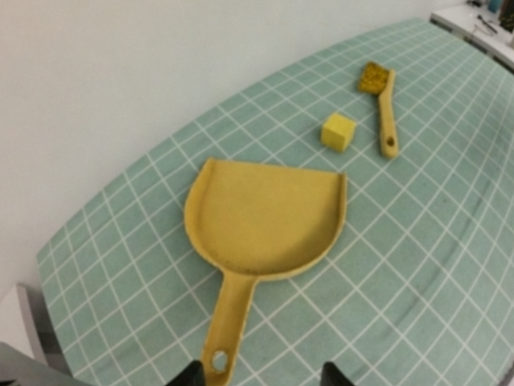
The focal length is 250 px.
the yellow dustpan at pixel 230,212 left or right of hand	left
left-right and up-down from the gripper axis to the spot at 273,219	right 0.007 m, up 0.071 m
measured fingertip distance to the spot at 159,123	0.353 m
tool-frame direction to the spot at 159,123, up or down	up
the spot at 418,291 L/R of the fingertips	right
